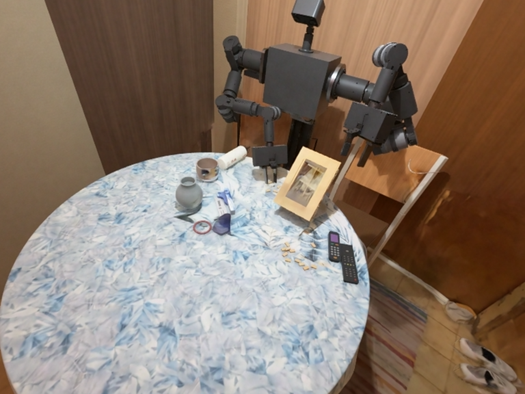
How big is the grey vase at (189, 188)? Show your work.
Physical size ≈ 12.4 cm
Edges: (189, 176), (189, 208)
Size in pixels = 208 - 176 = 32 px
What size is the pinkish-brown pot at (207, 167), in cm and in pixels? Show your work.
Physical size ≈ 10.4 cm
Edges: (195, 169), (219, 169)
Size in pixels = 219 - 195 = 24 px
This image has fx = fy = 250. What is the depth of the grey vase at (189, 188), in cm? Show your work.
Distance = focal length × physical size / size in pixels = 250 × 12.4 / 32 = 96.9 cm
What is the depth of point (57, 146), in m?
1.269
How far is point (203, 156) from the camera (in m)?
1.313
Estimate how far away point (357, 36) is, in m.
1.367
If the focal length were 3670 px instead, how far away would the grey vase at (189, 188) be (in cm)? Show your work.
Distance = focal length × physical size / size in pixels = 3670 × 12.4 / 32 = 1422.1 cm
